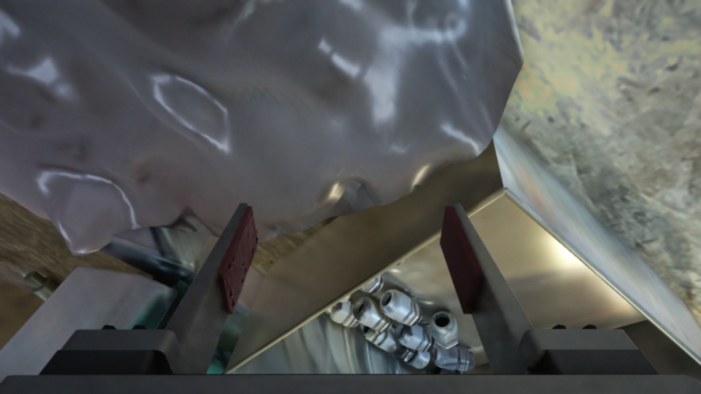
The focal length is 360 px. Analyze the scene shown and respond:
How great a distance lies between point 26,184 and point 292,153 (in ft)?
0.909

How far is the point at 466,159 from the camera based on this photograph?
8.25 inches

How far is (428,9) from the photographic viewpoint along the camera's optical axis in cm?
20.4

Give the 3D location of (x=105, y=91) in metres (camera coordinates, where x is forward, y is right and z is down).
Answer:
(0.293, -0.199, -0.086)

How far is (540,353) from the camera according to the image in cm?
8.8

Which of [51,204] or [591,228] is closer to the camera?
[591,228]

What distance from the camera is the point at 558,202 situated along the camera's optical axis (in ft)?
0.806

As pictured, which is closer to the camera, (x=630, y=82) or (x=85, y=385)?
(x=85, y=385)

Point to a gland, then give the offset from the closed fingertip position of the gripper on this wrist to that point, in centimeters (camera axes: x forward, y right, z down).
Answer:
(378, 321), offset (25.2, 3.2, 13.2)

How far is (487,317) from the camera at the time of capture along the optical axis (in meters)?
0.118

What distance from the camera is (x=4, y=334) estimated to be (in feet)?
2.829

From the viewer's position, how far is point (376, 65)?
22.0 cm

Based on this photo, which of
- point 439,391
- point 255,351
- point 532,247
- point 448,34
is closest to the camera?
point 439,391

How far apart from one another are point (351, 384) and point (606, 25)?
9.60 inches

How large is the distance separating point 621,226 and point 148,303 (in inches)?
16.52

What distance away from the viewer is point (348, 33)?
0.695 feet

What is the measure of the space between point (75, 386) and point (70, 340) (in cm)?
1.8

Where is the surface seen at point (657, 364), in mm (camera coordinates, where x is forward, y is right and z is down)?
(341, 291, 159)

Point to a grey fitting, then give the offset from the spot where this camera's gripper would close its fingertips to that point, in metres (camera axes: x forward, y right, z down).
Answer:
[448, 325], offset (0.234, 0.109, 0.129)
